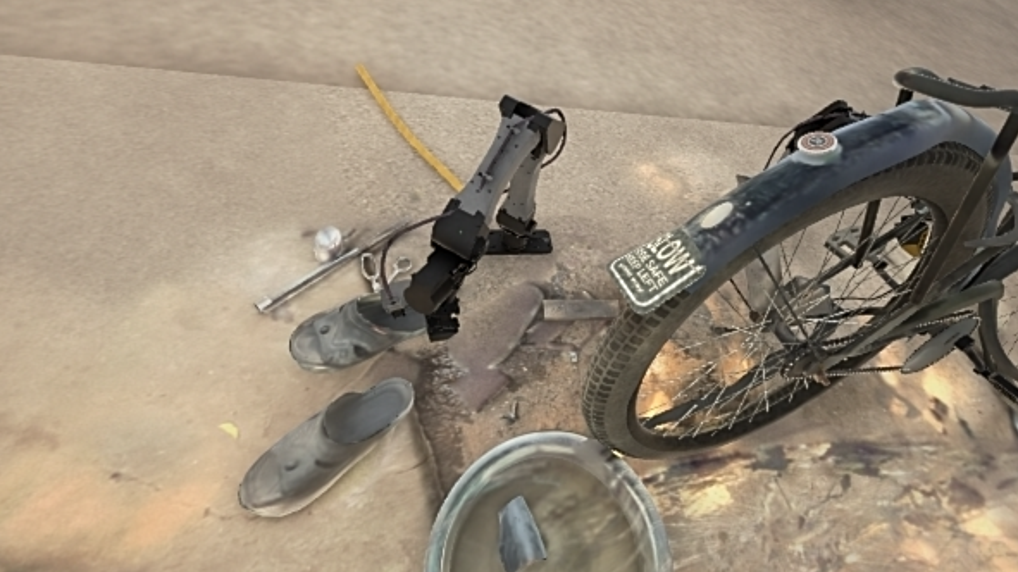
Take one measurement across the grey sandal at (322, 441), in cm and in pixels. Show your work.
Real size ~ 10.7 cm
Opposite edges: (304, 420), (346, 470)
Size in pixels = sqrt((346 - 304)**2 + (470 - 420)**2) = 65 px
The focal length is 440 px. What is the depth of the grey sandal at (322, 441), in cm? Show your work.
Depth = focal length * real size / size in pixels = 440 * 10.7 / 65 = 72.4 cm
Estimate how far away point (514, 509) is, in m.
0.764
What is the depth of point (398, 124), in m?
1.249
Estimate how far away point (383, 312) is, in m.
0.855
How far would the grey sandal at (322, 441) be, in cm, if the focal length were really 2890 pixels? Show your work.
Depth = focal length * real size / size in pixels = 2890 * 10.7 / 65 = 475.7 cm
